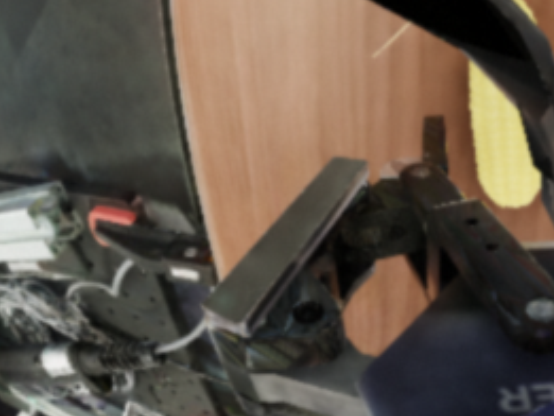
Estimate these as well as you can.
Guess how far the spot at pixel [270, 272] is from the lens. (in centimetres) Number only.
9.0
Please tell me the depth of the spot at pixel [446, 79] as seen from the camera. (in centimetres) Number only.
18.6
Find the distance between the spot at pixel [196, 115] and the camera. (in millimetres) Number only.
231
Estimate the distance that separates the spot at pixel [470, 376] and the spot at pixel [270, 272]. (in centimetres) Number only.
3.9
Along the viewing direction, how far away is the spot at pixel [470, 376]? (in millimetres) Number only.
69
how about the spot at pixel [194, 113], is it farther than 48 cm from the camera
No
